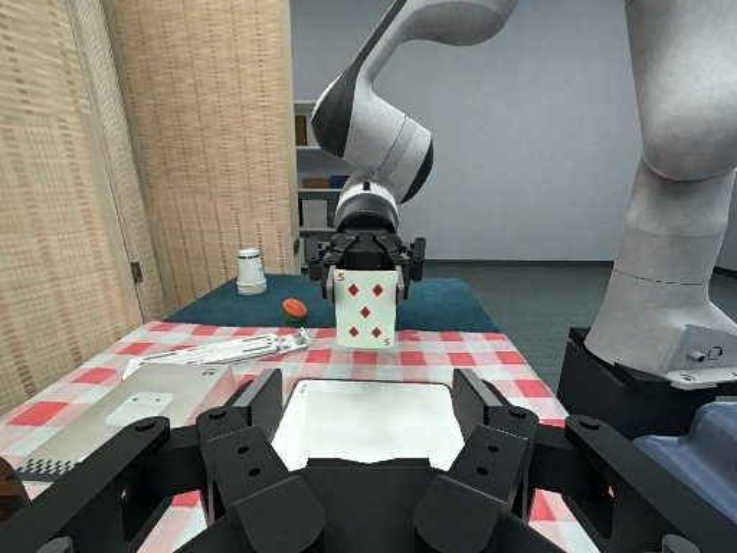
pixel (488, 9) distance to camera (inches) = 15.7
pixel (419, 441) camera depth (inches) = 14.2
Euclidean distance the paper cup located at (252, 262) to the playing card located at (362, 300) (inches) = 24.1
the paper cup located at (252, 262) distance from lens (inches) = 32.3
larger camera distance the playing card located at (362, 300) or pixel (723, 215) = pixel (723, 215)
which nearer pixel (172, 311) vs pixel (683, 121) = pixel (683, 121)
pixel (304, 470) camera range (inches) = 3.0
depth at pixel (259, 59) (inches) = 35.7
